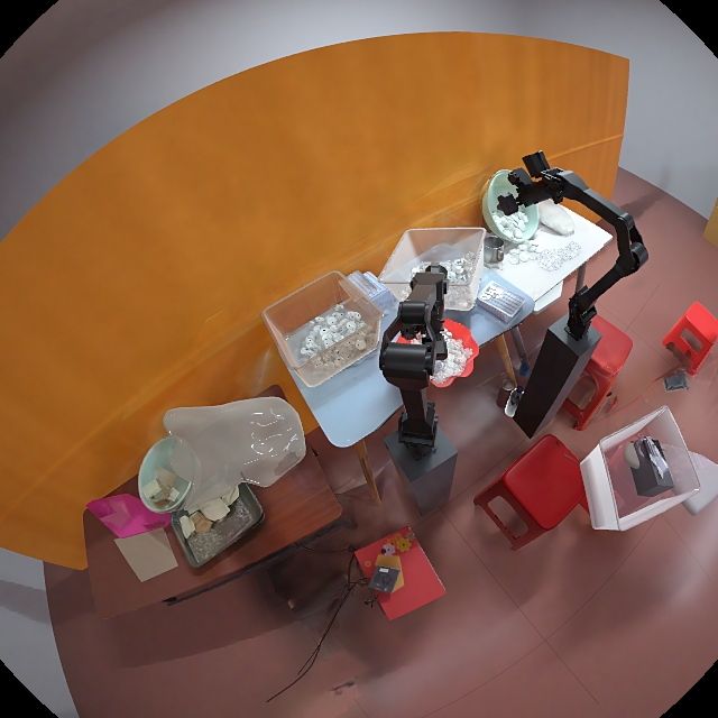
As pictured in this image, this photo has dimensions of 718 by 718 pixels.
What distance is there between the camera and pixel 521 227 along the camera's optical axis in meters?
1.214

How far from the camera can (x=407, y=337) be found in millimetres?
785

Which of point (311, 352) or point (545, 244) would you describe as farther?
point (545, 244)

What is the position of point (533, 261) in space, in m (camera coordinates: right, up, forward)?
(0.701, 0.390, 1.126)

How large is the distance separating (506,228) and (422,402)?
3.298 ft

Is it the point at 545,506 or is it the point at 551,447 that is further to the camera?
the point at 551,447

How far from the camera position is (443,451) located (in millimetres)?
765

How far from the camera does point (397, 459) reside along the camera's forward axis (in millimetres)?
781

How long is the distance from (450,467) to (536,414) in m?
0.615

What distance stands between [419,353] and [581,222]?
4.700 ft

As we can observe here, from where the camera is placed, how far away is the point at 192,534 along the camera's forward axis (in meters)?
0.919

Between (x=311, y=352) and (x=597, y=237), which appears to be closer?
(x=311, y=352)

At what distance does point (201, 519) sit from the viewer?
3.074 ft

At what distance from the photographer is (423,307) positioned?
0.494 m

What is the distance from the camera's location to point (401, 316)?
510 millimetres

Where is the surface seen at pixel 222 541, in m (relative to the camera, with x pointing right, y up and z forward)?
(-0.452, -0.604, 0.885)

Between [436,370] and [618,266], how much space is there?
1.822 ft
